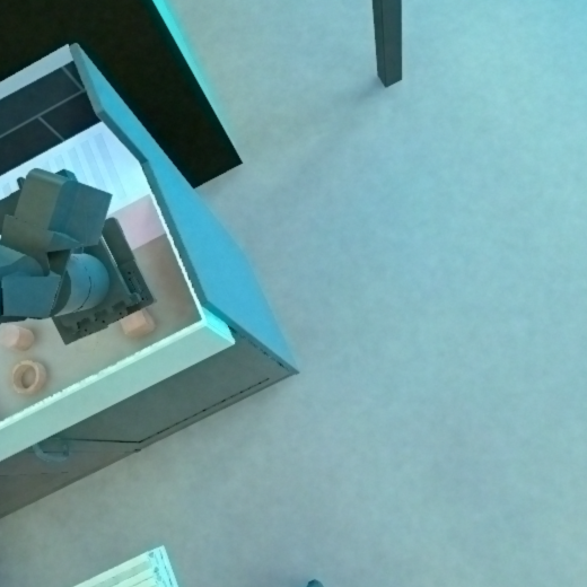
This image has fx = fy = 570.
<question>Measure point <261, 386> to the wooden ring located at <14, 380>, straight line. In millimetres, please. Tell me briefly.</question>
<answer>Looks like 456 millimetres.</answer>
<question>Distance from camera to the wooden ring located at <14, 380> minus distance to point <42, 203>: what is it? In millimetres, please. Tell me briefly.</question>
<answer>I'd say 238 millimetres.</answer>
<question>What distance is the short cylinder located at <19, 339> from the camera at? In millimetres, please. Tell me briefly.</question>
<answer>690 millimetres, roughly.</answer>
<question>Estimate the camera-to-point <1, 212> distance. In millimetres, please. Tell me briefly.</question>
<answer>It's about 542 millimetres away.</answer>
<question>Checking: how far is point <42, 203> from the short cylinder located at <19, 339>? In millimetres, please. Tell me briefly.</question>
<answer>I get 301 millimetres.</answer>
